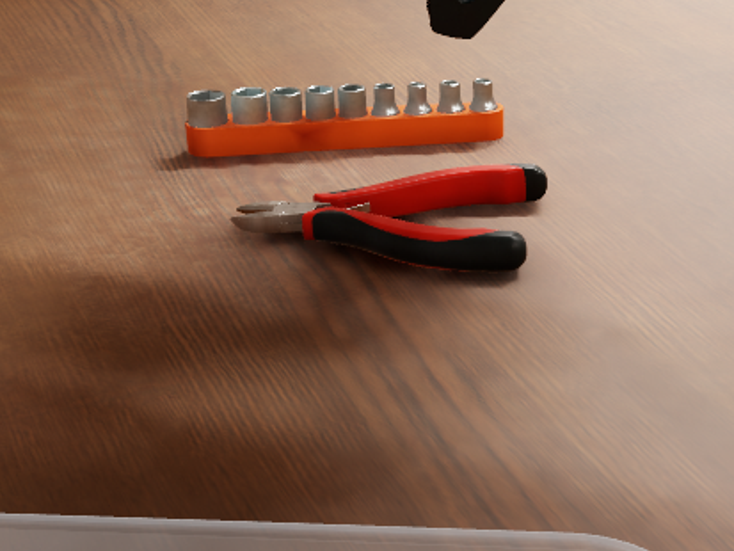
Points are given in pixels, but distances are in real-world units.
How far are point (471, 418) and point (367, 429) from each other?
3.0cm

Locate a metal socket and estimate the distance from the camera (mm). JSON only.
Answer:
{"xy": [212, 103], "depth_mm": 853}

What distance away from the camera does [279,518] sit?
0.579 metres

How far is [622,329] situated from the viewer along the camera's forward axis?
684 millimetres

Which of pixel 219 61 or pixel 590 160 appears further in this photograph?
pixel 219 61

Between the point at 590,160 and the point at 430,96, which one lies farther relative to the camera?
the point at 430,96

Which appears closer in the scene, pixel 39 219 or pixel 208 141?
pixel 39 219

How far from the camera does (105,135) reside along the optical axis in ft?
2.927

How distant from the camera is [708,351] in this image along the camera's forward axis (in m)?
0.665

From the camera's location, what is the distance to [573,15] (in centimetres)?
103.1

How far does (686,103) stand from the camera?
2.939 feet

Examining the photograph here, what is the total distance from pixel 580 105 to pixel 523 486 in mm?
338

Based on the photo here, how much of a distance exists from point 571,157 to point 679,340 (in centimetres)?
17.9

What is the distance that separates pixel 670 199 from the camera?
791 mm

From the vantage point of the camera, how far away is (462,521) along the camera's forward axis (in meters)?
0.572

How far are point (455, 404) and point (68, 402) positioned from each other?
0.114 metres

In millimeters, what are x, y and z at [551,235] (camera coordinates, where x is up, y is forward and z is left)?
(14, 763, -64)

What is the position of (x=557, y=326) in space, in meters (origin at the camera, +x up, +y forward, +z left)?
(-0.016, 0.689, -0.059)
